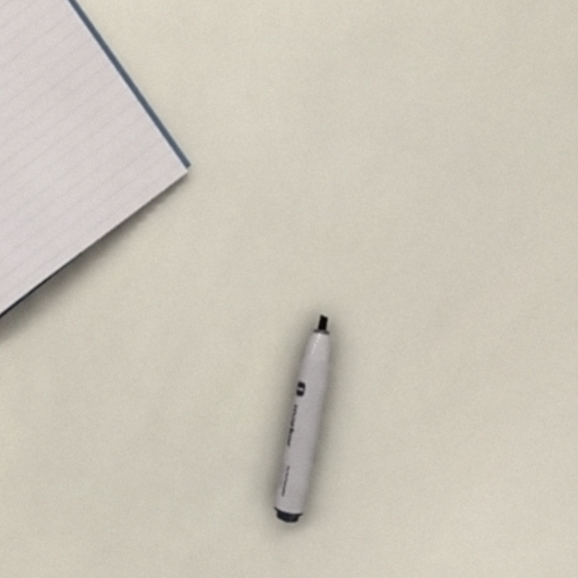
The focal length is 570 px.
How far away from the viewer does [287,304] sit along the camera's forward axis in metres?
0.337

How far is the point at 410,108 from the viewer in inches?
13.83

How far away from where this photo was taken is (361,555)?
34.0 cm

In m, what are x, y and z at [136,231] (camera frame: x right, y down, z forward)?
(-0.089, -0.031, 0.325)

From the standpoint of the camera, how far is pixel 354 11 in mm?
348

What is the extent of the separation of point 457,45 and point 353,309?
14.8cm

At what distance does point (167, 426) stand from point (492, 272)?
0.206 m

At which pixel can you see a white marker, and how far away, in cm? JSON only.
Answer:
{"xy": [296, 485], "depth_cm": 31.7}

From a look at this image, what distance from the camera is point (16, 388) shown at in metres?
0.310

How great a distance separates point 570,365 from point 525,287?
0.054 metres

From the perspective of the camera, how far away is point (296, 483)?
0.317m

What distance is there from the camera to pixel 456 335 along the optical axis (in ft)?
1.156

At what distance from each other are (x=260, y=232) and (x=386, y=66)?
10.9cm

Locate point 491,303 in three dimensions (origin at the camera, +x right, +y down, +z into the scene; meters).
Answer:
(0.111, 0.013, 0.356)

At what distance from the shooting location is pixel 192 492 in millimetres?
325
